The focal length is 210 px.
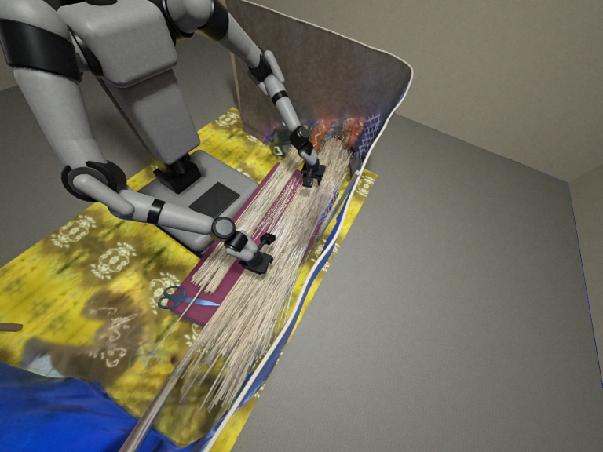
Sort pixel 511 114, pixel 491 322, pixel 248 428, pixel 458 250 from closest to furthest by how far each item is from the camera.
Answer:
1. pixel 248 428
2. pixel 491 322
3. pixel 458 250
4. pixel 511 114

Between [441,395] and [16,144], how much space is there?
108.67 inches

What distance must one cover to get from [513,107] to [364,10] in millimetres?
1292

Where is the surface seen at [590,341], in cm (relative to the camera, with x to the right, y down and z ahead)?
(146.5, 58.6, 104.0)

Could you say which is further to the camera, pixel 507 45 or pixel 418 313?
pixel 507 45

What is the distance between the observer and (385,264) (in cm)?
114.4

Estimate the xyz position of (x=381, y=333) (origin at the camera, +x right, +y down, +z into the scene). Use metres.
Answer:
(0.376, 0.506, 0.969)

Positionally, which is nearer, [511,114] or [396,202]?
[396,202]

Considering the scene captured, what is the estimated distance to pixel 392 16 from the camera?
1457 millimetres

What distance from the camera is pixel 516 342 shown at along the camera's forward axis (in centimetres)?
100.5

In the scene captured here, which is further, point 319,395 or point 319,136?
point 319,136

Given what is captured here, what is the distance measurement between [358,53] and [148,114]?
35.14 inches

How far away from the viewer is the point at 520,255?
1258 mm

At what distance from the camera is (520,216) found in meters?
1.42

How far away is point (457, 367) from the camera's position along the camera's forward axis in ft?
3.04

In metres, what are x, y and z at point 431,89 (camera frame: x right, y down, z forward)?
(1.039, -1.096, 1.643)

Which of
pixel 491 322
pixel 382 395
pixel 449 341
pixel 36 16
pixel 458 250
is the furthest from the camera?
pixel 458 250

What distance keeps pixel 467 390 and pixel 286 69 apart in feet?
5.92

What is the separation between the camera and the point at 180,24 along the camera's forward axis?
0.55 m

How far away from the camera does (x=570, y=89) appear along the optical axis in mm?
1297

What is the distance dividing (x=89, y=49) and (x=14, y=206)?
1.31m

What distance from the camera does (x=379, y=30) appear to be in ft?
5.07

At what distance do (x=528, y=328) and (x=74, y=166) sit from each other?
1839 millimetres
